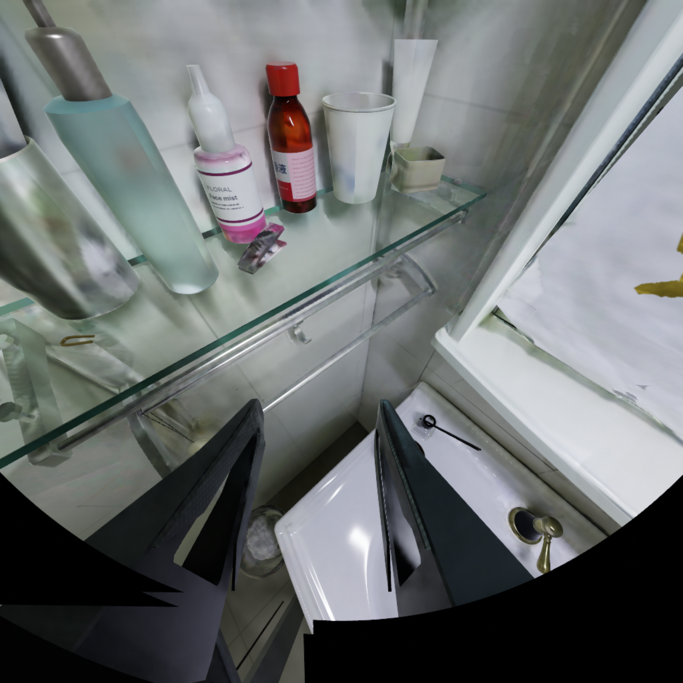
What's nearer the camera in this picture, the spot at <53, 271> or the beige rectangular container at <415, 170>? The spot at <53, 271>.
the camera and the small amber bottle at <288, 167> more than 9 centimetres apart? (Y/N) Y.
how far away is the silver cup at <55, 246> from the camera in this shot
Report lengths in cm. 13.9 centimetres.
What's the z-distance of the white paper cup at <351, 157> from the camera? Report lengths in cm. 23.6 centimetres.
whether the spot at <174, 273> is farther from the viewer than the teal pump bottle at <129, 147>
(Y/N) Y.
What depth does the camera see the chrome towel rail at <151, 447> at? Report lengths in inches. 10.2 inches.
